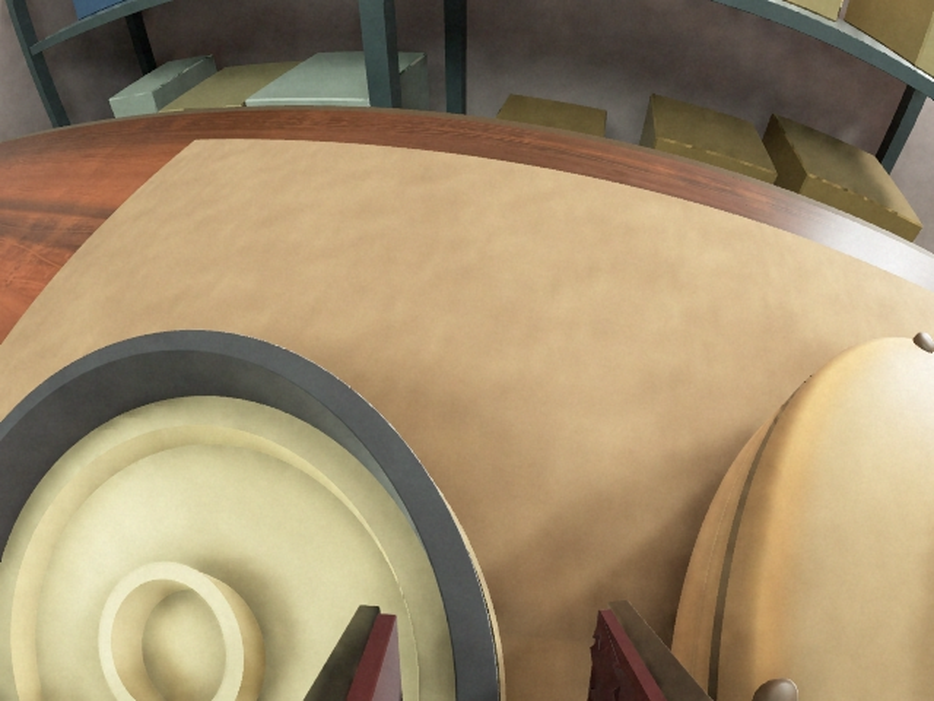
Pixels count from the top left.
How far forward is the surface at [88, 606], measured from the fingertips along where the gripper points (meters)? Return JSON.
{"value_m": 0.023}
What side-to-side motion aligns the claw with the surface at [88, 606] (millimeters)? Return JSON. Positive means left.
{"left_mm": 115}
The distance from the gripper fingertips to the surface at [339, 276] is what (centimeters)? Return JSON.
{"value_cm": 14.8}
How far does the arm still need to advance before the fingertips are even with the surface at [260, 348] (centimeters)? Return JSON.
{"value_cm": 3.1}
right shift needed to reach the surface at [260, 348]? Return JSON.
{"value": false}
